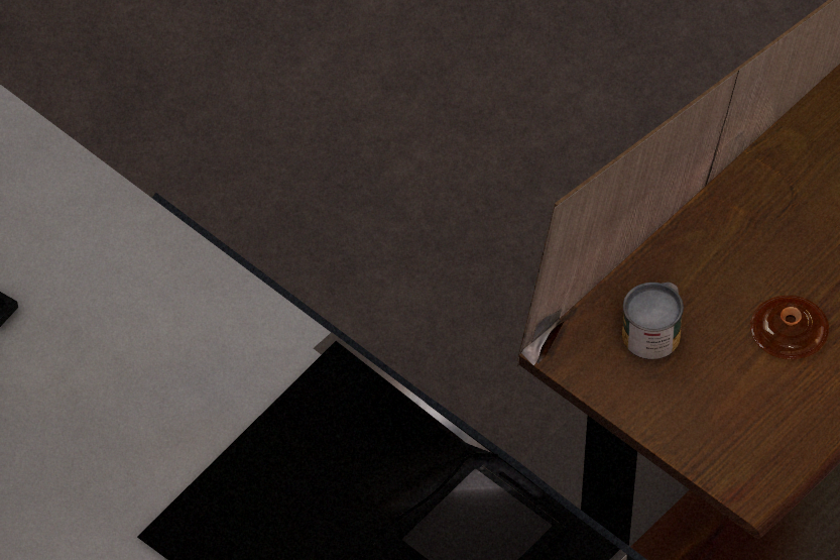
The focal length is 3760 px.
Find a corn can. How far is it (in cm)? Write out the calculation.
Pixel: (630, 337)
Edges: (622, 334), (679, 340)
Size in pixels = √((679 − 622)² + (340 − 334)²) = 57 px
Actual size ≈ 6.4 cm
Distance from the camera = focal length × actual size / size in pixels = 3760 × 6.4 / 57 = 422.2 cm
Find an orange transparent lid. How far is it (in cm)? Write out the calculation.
Pixel: (784, 320)
Edges: (750, 327), (828, 327)
Size in pixels = 828 − 750 = 78 px
Actual size ≈ 8.8 cm
Distance from the camera = focal length × actual size / size in pixels = 3760 × 8.8 / 78 = 424.2 cm
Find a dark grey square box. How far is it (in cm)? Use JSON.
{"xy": [495, 514], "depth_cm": 401.9}
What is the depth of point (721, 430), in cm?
412.3
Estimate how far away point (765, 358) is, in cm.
418.0
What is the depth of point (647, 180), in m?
4.181
